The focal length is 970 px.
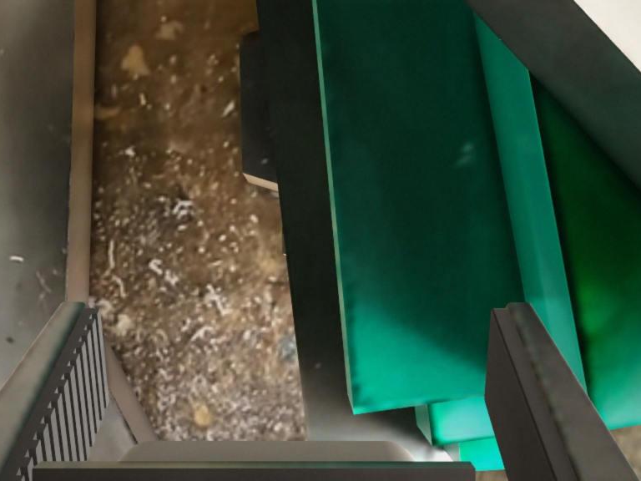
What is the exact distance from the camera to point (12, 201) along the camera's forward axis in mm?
542

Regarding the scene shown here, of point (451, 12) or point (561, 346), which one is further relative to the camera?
point (451, 12)

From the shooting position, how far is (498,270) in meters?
0.286

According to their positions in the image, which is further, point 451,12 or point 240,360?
point 240,360

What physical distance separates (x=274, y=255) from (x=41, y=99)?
0.164 meters

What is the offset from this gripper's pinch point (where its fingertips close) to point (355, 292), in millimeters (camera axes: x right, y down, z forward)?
(15, -2, 92)

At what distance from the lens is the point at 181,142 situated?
0.596 metres

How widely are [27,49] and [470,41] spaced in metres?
0.336

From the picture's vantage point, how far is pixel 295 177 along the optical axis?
0.438 m

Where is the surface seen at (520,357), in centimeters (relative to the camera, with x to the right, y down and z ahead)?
(3.3, 2.0, 16.1)

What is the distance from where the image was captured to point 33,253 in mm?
541

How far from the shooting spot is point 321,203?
17.22 inches

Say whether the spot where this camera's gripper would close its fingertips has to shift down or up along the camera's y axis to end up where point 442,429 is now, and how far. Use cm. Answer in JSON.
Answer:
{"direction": "down", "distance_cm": 4.8}

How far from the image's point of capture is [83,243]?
0.574 metres

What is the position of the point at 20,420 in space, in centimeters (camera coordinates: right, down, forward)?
(-4.4, 2.7, 14.3)

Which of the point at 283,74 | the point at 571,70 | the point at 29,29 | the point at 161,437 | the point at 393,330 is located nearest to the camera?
the point at 571,70

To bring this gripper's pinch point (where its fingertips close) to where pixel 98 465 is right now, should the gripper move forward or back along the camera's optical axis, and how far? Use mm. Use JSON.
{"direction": "back", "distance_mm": 134}

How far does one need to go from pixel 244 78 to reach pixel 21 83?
0.126 meters

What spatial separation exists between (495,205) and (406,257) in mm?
30

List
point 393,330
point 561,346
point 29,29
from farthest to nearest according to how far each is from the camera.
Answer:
1. point 29,29
2. point 393,330
3. point 561,346

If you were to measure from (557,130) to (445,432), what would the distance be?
0.136m

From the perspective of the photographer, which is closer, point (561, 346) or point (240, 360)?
point (561, 346)

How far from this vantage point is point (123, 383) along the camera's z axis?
1.887ft

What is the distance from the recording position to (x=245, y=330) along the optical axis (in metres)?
0.592

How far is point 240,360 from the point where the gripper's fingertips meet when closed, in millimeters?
404

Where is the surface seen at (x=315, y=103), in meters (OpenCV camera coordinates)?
(-0.002, -0.062, 0.439)
